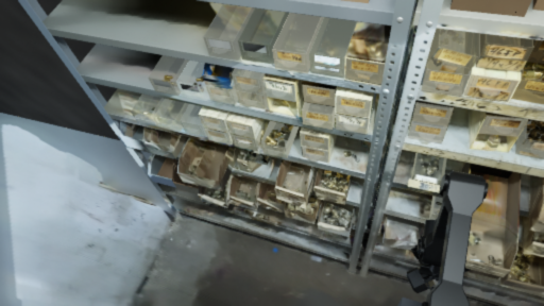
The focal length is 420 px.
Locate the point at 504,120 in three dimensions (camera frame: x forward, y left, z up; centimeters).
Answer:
(93.9, -52.4, 7.3)

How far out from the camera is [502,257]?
110.8cm

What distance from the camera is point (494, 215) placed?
1168mm

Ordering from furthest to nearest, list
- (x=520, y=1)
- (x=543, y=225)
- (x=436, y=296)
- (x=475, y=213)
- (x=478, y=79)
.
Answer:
(x=475, y=213)
(x=543, y=225)
(x=478, y=79)
(x=436, y=296)
(x=520, y=1)

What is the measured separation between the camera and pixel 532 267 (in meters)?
1.455

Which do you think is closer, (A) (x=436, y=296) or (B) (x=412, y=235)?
(A) (x=436, y=296)

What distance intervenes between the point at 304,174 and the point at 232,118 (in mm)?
399

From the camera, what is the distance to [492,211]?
3.848ft

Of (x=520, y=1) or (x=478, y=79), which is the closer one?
(x=520, y=1)

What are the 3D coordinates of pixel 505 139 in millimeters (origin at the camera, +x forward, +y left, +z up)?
(1053, -591, 34)

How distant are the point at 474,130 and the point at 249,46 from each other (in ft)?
1.941

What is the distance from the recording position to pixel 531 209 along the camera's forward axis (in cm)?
114.6

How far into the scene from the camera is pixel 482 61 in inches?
32.47

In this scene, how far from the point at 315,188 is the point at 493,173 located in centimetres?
55.0

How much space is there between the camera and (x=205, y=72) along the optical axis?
1.181 m

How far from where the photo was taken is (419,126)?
1.044 m

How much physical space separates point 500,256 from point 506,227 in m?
0.082
